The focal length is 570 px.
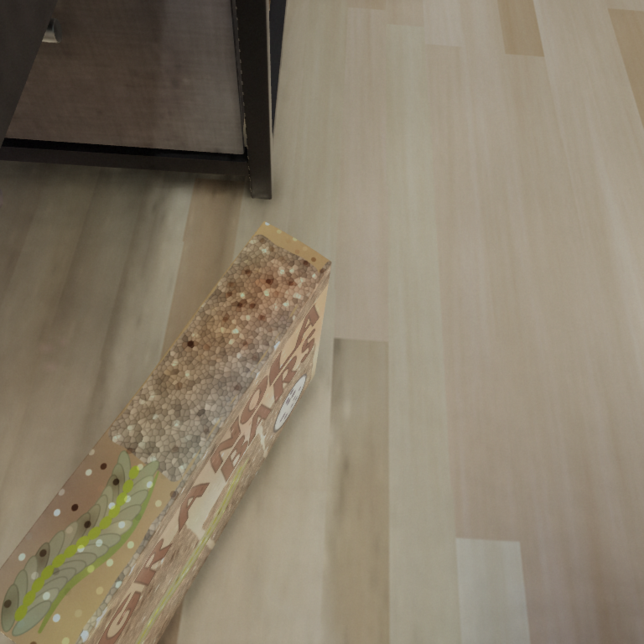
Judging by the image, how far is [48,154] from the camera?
36.6cm

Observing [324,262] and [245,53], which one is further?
[245,53]

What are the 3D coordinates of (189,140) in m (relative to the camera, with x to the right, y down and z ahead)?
(-0.083, -0.113, 0.354)

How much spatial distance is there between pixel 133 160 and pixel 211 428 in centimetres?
23.8

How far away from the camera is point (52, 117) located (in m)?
0.342

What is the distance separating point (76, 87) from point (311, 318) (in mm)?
200

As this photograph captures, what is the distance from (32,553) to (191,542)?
80 mm

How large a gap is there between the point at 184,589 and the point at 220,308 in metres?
0.147

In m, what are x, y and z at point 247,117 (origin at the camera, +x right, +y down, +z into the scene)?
(-0.043, -0.119, 0.333)

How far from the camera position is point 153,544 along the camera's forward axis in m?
0.188

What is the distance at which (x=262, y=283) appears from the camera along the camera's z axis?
0.221 metres

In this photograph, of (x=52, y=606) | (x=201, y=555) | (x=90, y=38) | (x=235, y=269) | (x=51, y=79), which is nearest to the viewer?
(x=52, y=606)

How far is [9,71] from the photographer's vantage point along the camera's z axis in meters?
0.094

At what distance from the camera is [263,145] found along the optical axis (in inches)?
13.84

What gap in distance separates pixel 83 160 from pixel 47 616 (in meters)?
0.289

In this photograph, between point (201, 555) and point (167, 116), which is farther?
point (167, 116)

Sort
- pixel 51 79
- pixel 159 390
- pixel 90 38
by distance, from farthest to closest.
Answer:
pixel 51 79 → pixel 90 38 → pixel 159 390

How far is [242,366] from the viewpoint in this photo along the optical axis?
8.12 inches

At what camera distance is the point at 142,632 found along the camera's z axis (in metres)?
0.229

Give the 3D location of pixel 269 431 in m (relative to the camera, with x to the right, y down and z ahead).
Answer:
(-0.027, 0.055, 0.289)

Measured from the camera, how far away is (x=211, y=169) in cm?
37.3

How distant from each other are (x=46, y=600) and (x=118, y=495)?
34 mm

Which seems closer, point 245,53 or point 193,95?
point 245,53
